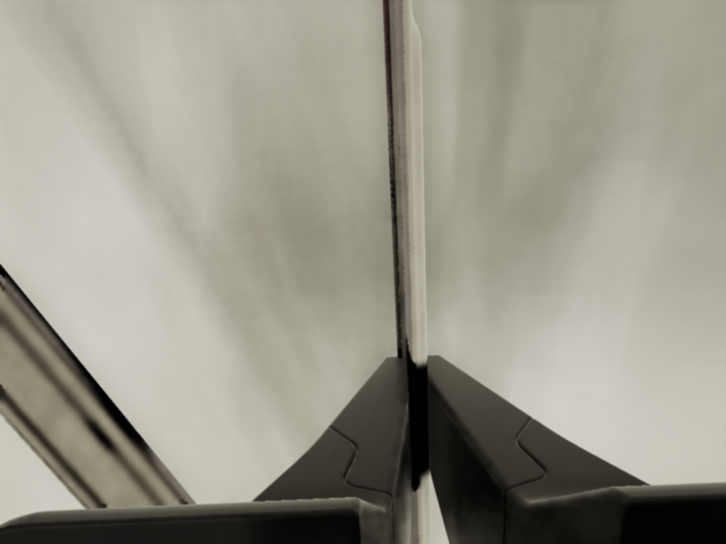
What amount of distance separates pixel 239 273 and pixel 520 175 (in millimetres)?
71

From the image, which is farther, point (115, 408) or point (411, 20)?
point (115, 408)

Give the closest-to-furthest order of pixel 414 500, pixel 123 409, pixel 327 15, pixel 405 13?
pixel 405 13 → pixel 414 500 → pixel 327 15 → pixel 123 409

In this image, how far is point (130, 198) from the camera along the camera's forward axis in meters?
0.128

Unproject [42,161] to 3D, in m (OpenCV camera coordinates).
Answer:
(-0.075, -0.026, 0.125)

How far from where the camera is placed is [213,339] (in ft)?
0.457

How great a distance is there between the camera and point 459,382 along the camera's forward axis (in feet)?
0.299

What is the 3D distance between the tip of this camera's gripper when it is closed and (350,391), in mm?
37

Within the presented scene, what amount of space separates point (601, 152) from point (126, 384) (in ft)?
0.435

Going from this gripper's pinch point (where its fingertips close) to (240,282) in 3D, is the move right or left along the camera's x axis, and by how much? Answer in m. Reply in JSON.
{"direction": "left", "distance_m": 0.040}

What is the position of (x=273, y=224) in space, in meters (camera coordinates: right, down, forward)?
(-0.022, -0.011, 0.129)

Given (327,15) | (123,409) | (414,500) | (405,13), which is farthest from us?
(123,409)

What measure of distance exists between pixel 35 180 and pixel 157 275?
0.035m

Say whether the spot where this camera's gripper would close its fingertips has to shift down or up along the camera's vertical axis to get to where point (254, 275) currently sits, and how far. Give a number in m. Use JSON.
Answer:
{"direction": "up", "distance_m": 0.022}

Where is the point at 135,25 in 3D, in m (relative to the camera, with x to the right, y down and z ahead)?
(-0.049, -0.053, 0.116)

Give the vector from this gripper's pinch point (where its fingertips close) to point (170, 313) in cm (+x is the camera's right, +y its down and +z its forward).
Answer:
(-5.9, -1.2, 2.6)

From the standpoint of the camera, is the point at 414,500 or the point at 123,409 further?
the point at 123,409

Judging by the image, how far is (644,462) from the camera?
150mm

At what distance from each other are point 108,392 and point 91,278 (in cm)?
3.3

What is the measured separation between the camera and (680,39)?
116mm

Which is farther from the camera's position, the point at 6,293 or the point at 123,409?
the point at 123,409

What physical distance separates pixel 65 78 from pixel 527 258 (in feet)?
0.374

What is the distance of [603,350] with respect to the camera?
0.139 metres

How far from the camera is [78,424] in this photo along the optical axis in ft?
0.342

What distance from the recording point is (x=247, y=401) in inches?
5.72

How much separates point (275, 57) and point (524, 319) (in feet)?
0.284

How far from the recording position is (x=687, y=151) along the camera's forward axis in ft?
0.404
